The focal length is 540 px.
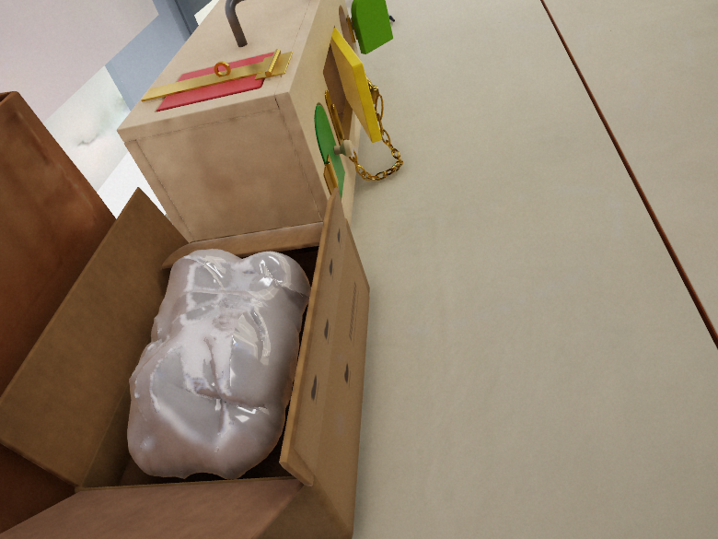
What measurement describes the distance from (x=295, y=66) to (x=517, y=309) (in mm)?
201

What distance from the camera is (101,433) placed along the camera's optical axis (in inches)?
9.68

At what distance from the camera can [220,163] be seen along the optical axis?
341 millimetres

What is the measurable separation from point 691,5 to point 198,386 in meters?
0.62

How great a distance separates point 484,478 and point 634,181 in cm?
24.6

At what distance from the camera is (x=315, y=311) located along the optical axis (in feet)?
0.73

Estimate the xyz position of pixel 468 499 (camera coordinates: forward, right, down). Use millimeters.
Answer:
(248, 49, 104)

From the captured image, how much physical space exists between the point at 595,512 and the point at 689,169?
0.836ft

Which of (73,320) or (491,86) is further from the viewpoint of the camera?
(491,86)

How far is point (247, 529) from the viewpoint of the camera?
6.56 inches

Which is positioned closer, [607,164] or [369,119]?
[607,164]

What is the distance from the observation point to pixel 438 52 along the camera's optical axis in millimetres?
617

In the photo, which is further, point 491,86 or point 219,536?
point 491,86

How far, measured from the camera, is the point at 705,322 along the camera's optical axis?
28.8 cm

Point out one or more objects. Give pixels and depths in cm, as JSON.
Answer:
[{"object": "wooden latch box", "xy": [260, 63], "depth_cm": 34.6}, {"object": "brown cardboard box", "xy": [84, 364], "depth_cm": 24.7}, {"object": "plastic bag", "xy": [210, 422], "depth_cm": 21.5}]

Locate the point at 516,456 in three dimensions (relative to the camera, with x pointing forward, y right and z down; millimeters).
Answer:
(257, 74, 88)

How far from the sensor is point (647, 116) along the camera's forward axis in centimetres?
42.6

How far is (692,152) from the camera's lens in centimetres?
38.1
